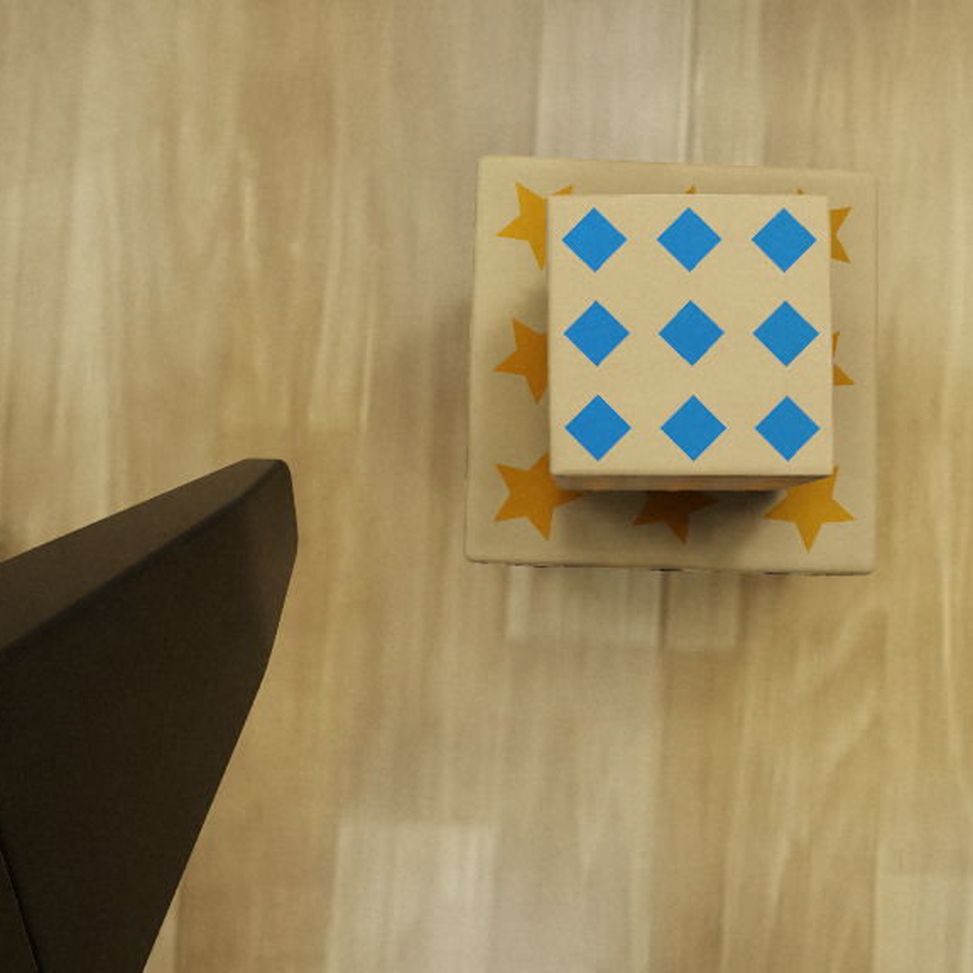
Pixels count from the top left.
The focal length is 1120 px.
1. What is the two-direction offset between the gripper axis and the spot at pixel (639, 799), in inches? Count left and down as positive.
(0.1, 3.3)
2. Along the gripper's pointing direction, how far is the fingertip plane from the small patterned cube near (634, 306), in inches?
0.4
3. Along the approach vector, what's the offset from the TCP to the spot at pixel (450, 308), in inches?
3.6
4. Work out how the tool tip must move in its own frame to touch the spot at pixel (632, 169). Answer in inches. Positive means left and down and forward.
(0.2, -1.0, 1.9)
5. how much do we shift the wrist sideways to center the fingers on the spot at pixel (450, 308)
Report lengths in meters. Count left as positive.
0.037
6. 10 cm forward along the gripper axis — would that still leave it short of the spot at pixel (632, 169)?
No
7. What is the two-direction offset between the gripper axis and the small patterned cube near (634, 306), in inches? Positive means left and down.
(0.2, -0.8)
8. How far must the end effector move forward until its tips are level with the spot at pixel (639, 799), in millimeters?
49
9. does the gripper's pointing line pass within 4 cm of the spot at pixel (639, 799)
No
